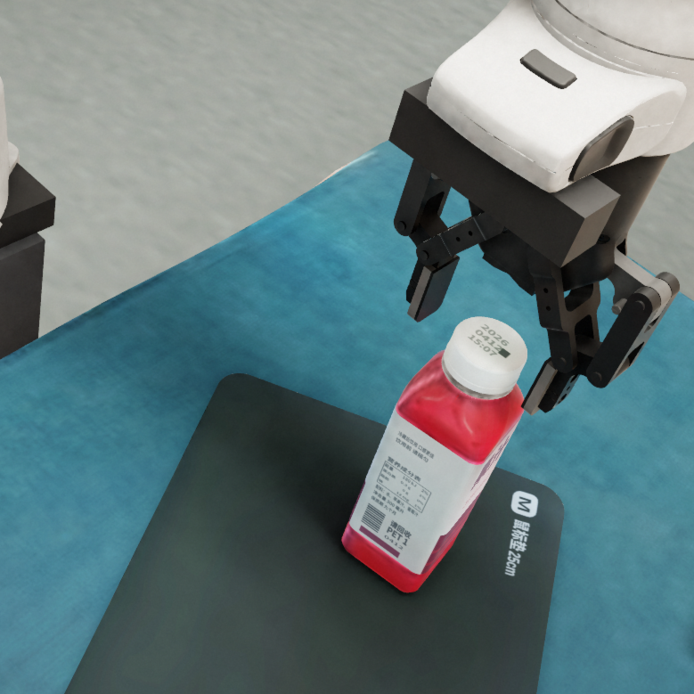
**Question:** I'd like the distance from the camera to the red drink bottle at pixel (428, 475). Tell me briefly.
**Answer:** 620 mm, roughly.

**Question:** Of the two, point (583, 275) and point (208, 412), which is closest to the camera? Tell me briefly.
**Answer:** Point (583, 275).

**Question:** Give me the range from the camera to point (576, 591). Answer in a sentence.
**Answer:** That's 726 mm.

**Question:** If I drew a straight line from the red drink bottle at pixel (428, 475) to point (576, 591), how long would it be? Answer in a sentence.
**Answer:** That's roughly 169 mm.

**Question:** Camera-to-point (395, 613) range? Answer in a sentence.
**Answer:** Its depth is about 680 mm.

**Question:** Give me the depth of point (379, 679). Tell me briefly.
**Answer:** Somewhere near 648 mm.

